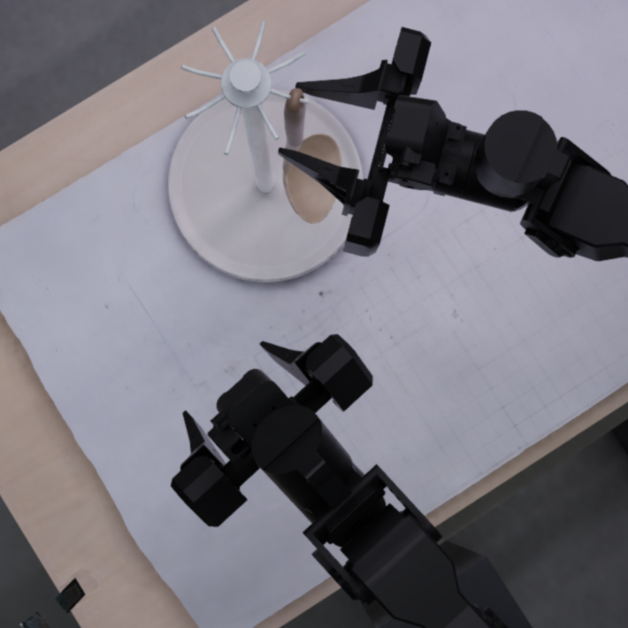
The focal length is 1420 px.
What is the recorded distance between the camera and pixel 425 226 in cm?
154.5

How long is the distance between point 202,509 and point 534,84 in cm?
66.5

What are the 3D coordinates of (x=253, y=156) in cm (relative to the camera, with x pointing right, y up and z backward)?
(-5.8, 15.1, -136.0)

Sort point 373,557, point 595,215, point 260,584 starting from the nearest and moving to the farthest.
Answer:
1. point 373,557
2. point 595,215
3. point 260,584

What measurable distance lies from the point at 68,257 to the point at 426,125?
557 mm

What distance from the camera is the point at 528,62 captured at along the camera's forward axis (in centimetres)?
156.9

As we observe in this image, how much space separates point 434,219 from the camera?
154.7cm

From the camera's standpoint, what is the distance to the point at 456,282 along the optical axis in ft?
5.050

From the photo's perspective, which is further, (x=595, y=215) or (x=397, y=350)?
(x=397, y=350)

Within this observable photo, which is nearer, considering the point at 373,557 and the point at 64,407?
the point at 373,557

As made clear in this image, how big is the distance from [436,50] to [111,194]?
1.275 feet

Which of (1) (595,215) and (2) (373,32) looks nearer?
(1) (595,215)

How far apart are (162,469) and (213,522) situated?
341mm

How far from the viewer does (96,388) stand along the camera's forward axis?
4.984ft

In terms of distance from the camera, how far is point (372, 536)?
3.464ft

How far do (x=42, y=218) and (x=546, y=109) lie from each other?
561 mm

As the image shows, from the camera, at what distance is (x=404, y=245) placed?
154.3 cm

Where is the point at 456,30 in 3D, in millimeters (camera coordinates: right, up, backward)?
(157, 312, -1571)

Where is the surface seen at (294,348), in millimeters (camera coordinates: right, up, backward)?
(-21, -37, -1528)

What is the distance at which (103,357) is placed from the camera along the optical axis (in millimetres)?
1523

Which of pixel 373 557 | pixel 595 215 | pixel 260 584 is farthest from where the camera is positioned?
pixel 260 584

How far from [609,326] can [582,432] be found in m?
0.135

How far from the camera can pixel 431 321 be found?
1534 mm
